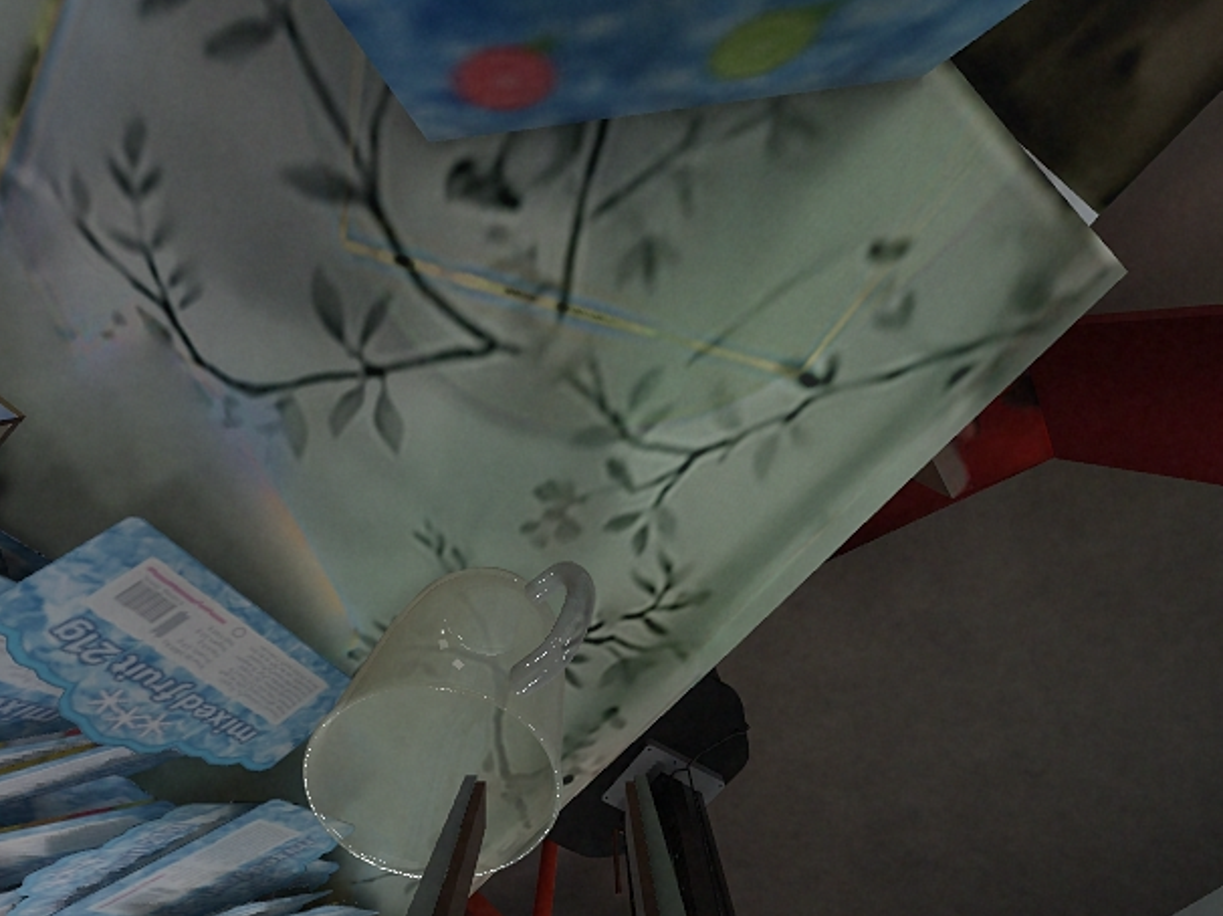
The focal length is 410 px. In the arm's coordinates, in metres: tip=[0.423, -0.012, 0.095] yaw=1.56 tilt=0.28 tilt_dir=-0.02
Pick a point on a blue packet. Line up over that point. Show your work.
Blue packet: at (196, 644)
Spot straight below the gripper: (556, 780)
Offset right in the image ≈ -0.175 m
Offset up in the image ≈ 0.000 m
Image right, in the arm's axes = (cos(yaw), sin(yaw)) = (cos(1.56), sin(1.56)) = (0.011, 1.000)
Image up, in the arm's axes = (-sin(yaw), cos(yaw)) = (-1.000, 0.011)
Move = offset right × image right + offset up × image up = -0.175 × (0.011, 1.000) + 0.000 × (-1.000, 0.011) = (-0.002, -0.175) m
Target = tip + move = (0.423, -0.012) + (-0.002, -0.175) = (0.421, -0.187) m
Distance to move = √((-0.002)² + (-0.175)²) = 0.175 m
Lined up already (within 0.02 m)? 0.175 ≥ 0.02, so no
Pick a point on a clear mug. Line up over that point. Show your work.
Clear mug: at (461, 711)
Spot straight below the gripper: (556, 780)
Offset right in the image ≈ -0.052 m
Offset up in the image ≈ -0.040 m, after correcting for the viewing angle (in raw pixels, the point is above the landing spot)
Image right, in the arm's axes = (cos(yaw), sin(yaw)) = (cos(1.56), sin(1.56)) = (0.011, 1.000)
Image up, in the arm's axes = (-sin(yaw), cos(yaw)) = (-1.000, 0.011)
Move = offset right × image right + offset up × image up = -0.052 × (0.011, 1.000) + (-0.040) × (-1.000, 0.011) = (0.039, -0.052) m
Target = tip + move = (0.423, -0.012) + (0.039, -0.052) = (0.462, -0.064) m
Distance to move = √(0.039² + (-0.052)²) = 0.065 m
Lined up already (within 0.02 m)? 0.065 ≥ 0.02, so no
